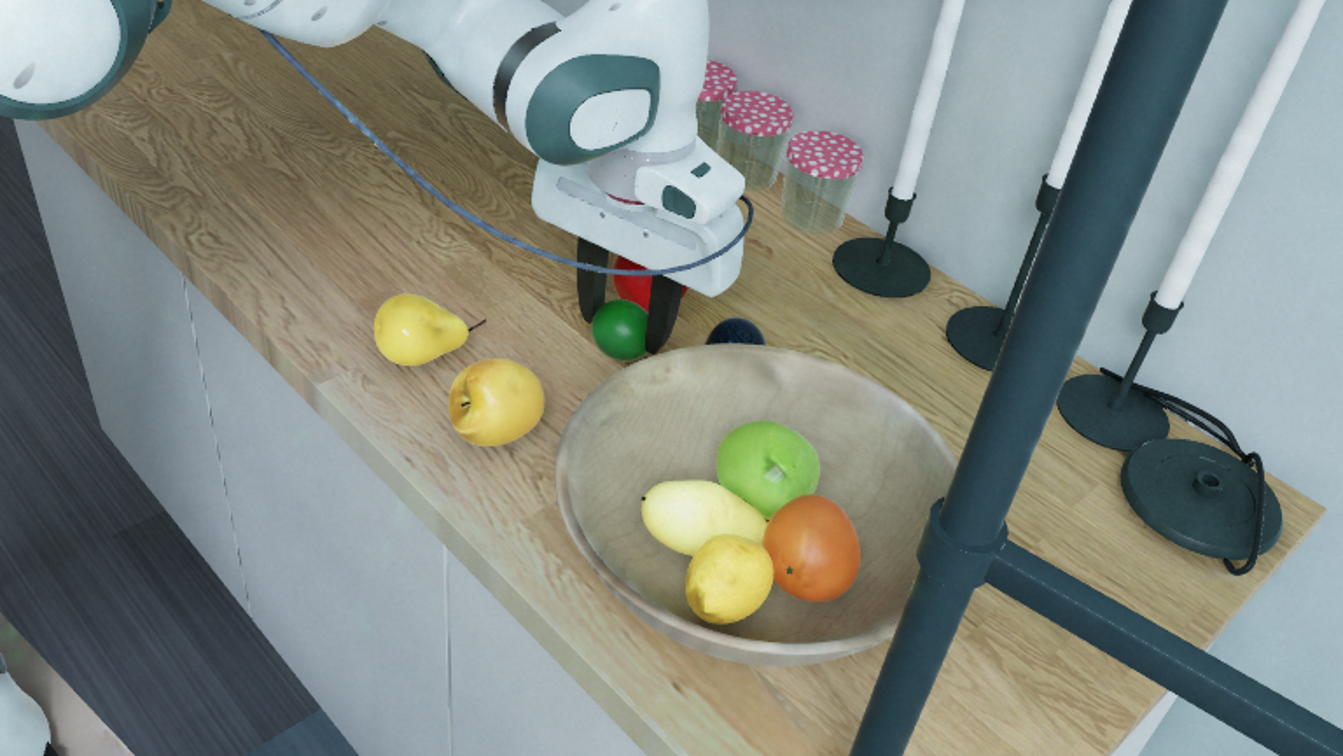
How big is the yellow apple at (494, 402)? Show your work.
Actual size: about 8.2 cm
Edge pixels: (449, 402), (543, 402)
Apparent size = 543 - 449 = 94 px
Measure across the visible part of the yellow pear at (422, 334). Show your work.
Actual size: about 8.3 cm
Edge pixels: (376, 318), (459, 348)
Apparent size = sqrt((459 - 376)^2 + (348 - 318)^2) = 88 px
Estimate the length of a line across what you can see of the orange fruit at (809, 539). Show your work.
Actual size: about 8.2 cm
Edge pixels: (796, 497), (828, 599)
Apparent size = sqrt((828 - 796)^2 + (599 - 497)^2) = 107 px
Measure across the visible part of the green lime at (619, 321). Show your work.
Actual size: about 5.6 cm
Edge pixels: (618, 360), (620, 299)
Apparent size = sqrt((620 - 618)^2 + (360 - 299)^2) = 61 px
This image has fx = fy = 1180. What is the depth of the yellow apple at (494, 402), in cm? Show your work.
Distance from the camera = focal length * actual size / apparent size = 1180 * 8.2 / 94 = 102.9 cm
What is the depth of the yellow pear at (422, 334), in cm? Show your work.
Distance from the camera = focal length * actual size / apparent size = 1180 * 8.3 / 88 = 111.3 cm
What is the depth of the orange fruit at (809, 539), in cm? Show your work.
Distance from the camera = focal length * actual size / apparent size = 1180 * 8.2 / 107 = 90.4 cm
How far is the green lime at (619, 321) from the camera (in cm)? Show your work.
Distance from the camera = focal length * actual size / apparent size = 1180 * 5.6 / 61 = 108.3 cm
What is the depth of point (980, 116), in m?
1.222
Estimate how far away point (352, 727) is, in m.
1.569
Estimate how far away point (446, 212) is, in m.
1.321
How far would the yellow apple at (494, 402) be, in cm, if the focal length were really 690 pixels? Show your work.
Distance from the camera = focal length * actual size / apparent size = 690 * 8.2 / 94 = 60.2 cm
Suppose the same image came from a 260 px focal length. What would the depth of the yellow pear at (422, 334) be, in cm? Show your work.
Distance from the camera = focal length * actual size / apparent size = 260 * 8.3 / 88 = 24.5 cm
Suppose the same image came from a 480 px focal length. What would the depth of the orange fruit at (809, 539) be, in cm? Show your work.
Distance from the camera = focal length * actual size / apparent size = 480 * 8.2 / 107 = 36.8 cm
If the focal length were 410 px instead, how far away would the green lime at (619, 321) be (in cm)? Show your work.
Distance from the camera = focal length * actual size / apparent size = 410 * 5.6 / 61 = 37.6 cm
